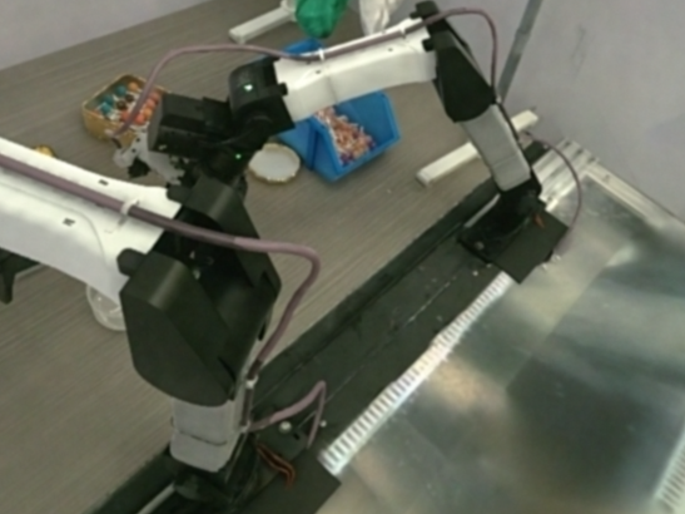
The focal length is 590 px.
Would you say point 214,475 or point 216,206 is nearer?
point 216,206

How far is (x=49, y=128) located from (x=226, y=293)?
2.484 feet

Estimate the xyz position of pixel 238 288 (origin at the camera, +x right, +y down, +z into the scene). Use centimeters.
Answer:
(-6.7, 2.1, 40.3)

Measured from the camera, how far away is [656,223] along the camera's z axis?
1.083 m

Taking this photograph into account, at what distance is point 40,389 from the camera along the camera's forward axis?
0.763m

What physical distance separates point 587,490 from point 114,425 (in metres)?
0.607

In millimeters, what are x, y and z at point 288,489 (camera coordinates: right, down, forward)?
(-60, 274, 721)

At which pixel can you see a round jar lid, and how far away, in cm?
[283,164], 103.1 cm

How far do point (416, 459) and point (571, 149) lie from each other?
29.29 inches

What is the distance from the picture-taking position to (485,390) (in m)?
0.831

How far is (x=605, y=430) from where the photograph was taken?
81.9 centimetres

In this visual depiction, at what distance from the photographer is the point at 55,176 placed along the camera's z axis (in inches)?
13.69

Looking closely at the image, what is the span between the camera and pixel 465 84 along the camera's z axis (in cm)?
67.9

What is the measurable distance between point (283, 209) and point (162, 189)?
0.612 m

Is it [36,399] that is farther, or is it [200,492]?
[36,399]

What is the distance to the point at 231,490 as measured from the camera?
2.097 ft

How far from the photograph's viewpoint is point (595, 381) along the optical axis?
0.863 m

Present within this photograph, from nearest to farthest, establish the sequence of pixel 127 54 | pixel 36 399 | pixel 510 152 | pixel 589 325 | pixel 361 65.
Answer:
pixel 361 65 → pixel 36 399 → pixel 510 152 → pixel 589 325 → pixel 127 54
